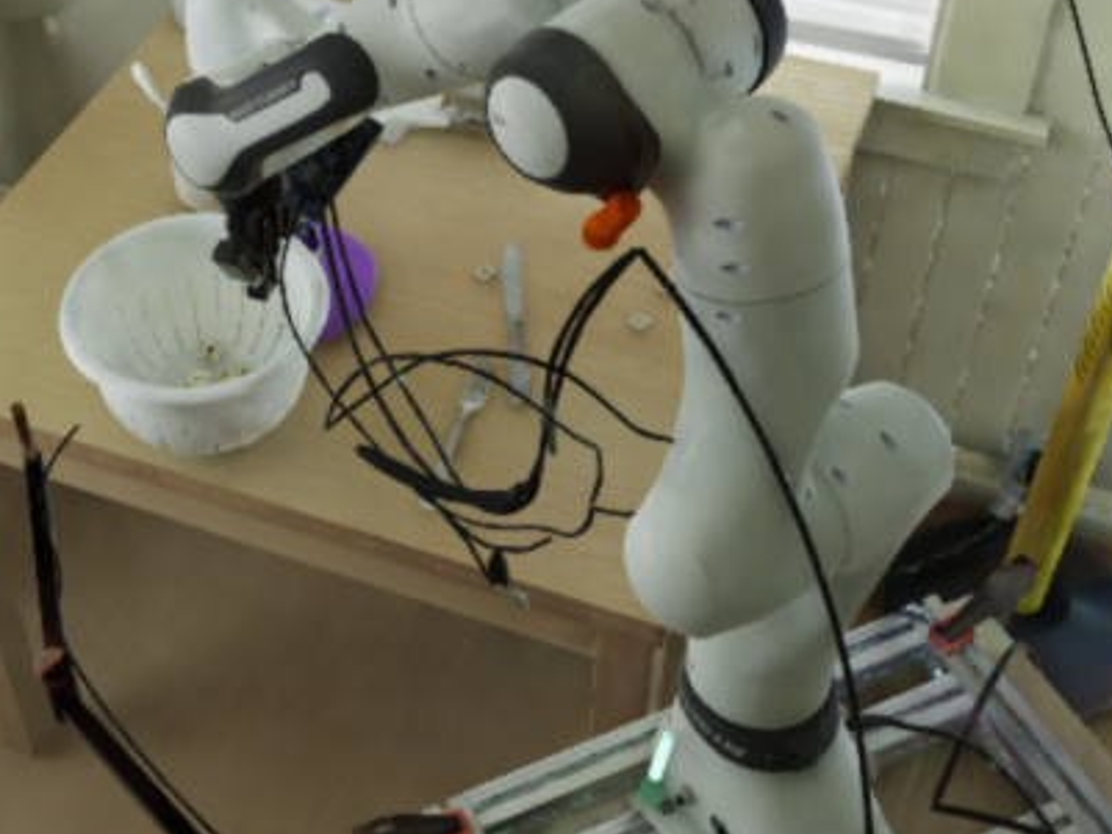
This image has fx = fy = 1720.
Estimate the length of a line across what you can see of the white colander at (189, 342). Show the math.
Actual span ≈ 25.6 cm
Opposite edges: (113, 238), (258, 437)
Apparent span = √((258 − 113)² + (437 − 238)²) = 246 px
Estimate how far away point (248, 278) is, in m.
1.583
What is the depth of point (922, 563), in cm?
243.3
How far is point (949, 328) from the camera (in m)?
2.427
